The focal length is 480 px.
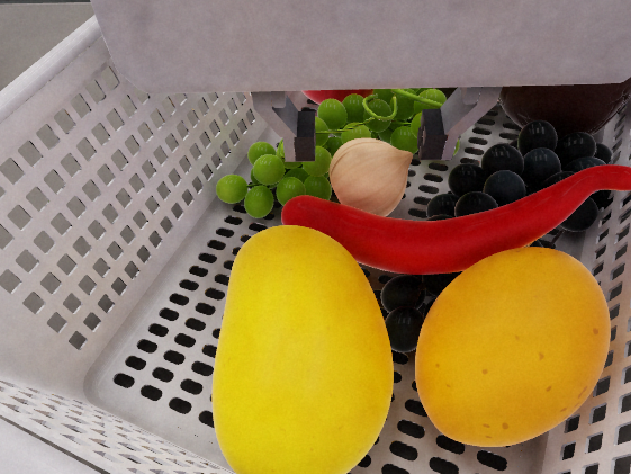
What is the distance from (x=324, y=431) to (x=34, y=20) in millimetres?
511

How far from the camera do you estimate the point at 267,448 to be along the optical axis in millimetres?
141

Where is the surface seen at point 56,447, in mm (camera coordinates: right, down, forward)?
(-116, 95, 201)

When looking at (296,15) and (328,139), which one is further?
(328,139)

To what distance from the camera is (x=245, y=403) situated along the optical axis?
0.482ft

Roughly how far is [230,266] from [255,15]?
0.130m

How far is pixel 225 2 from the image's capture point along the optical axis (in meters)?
0.170

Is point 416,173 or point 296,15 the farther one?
point 416,173

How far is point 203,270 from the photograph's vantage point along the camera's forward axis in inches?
10.30

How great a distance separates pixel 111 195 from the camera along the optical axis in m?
0.220

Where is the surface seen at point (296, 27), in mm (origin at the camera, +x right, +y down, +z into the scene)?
(-8, -71, 177)

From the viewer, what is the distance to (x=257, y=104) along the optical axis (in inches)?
8.30

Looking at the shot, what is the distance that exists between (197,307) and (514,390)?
157mm

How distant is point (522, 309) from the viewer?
15.3 cm

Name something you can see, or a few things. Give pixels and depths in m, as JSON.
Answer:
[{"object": "fake onion", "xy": [385, 173], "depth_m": 0.237}, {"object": "orange fake fruit", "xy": [534, 337], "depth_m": 0.148}, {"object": "yellow fake mango", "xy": [278, 379], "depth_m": 0.148}, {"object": "red fake chili pepper", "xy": [424, 250], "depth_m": 0.198}]

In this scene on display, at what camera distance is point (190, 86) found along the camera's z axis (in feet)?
0.639

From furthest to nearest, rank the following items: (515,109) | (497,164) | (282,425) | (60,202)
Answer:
1. (515,109)
2. (497,164)
3. (60,202)
4. (282,425)

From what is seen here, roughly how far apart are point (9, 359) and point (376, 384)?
0.457ft
